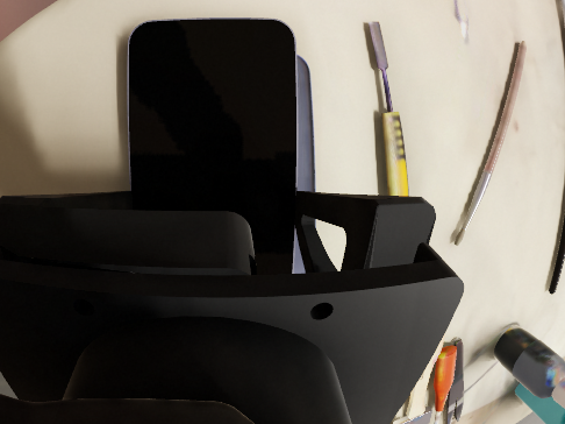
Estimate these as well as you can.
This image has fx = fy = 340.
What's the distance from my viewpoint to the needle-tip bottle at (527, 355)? 20.6 cm
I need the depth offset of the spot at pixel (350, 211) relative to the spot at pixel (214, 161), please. -4.9 cm
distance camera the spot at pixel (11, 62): 12.7 cm
